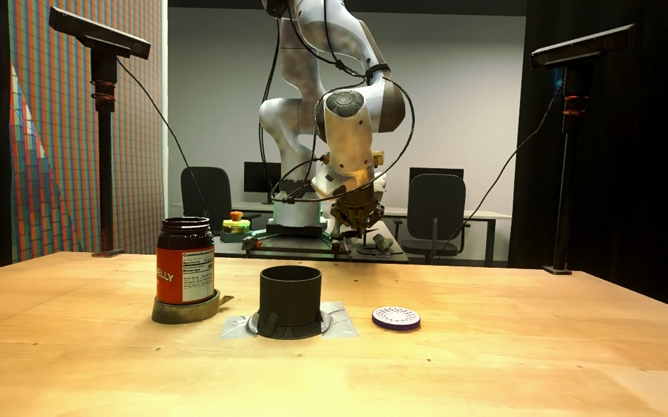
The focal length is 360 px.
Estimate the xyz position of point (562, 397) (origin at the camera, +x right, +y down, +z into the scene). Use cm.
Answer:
(20.8, 17.2, 32.9)

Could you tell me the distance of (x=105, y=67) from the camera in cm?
77.2

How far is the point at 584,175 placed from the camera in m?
0.889

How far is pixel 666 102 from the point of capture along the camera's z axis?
0.680 m

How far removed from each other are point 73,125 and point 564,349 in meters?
1.476

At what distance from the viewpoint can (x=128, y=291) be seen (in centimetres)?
57.6

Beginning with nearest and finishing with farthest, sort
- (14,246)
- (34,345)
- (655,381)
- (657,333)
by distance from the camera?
1. (655,381)
2. (34,345)
3. (657,333)
4. (14,246)

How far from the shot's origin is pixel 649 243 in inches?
27.82

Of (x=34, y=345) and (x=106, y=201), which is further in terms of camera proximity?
(x=106, y=201)

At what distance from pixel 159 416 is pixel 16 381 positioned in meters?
0.152

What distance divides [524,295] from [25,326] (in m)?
0.729

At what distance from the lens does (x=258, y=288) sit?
2.010ft

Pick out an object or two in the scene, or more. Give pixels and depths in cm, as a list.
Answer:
- black jar holder (301,285): 43.5 cm
- stop button (239,229): 110.3 cm
- ring (183,314): 45.7 cm

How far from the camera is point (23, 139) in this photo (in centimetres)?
103.4

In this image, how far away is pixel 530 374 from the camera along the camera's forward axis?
36.7cm

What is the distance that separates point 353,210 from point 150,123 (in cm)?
136.1

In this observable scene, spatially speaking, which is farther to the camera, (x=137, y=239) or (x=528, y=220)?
(x=137, y=239)

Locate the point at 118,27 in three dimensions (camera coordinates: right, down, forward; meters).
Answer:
(-0.865, -0.726, 1.450)
